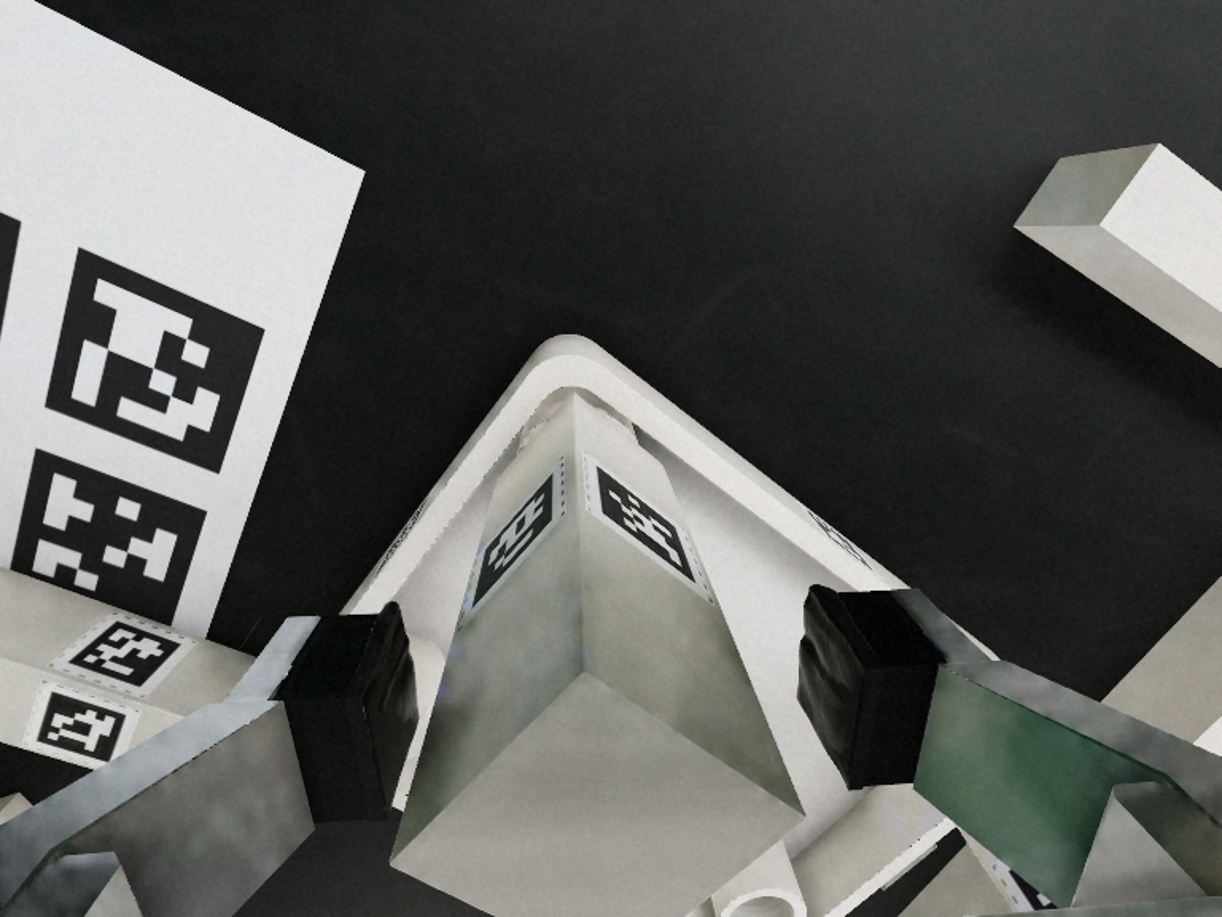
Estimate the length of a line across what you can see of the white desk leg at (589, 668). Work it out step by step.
True size ≈ 4.5 cm
Endpoints: (455, 631), (766, 719)
Size in the image = √((766 - 455)² + (719 - 631)²) = 323 px
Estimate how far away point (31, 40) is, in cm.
14.1
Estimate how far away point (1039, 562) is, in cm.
21.1
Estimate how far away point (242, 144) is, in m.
0.151
